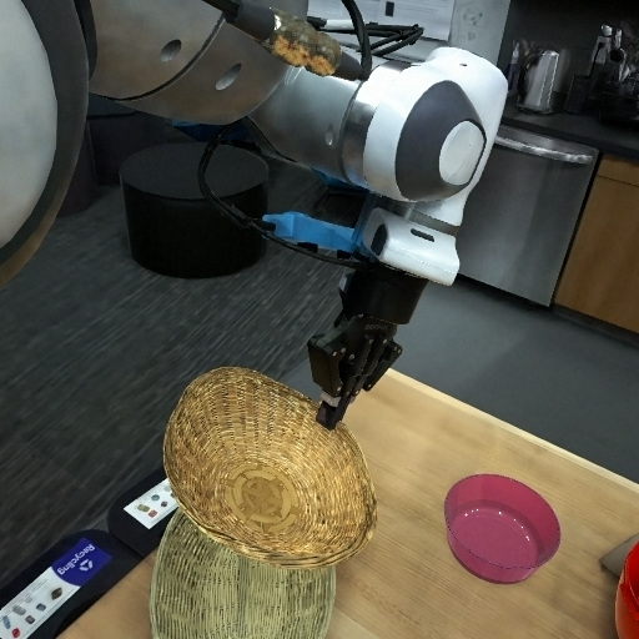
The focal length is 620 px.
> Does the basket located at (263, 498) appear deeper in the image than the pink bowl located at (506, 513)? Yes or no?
No.
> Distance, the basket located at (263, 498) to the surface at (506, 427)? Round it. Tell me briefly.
Close to 15 inches.
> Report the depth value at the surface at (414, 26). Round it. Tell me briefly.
19 inches, roughly.
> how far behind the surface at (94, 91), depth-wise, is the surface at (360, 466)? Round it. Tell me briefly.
13 inches farther.
